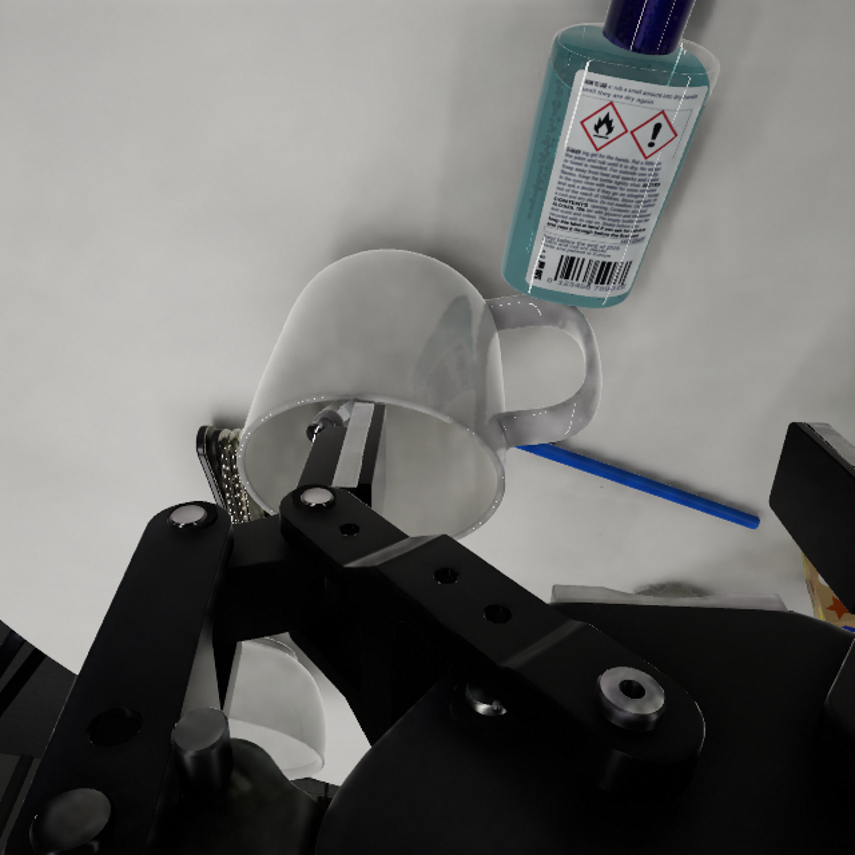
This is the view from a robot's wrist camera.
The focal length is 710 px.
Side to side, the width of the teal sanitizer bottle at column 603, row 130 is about 0.05 m.
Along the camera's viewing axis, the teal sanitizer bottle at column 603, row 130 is 0.21 m out.
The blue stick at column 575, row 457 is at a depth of 0.37 m.
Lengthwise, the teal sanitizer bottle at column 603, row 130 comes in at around 0.09 m.
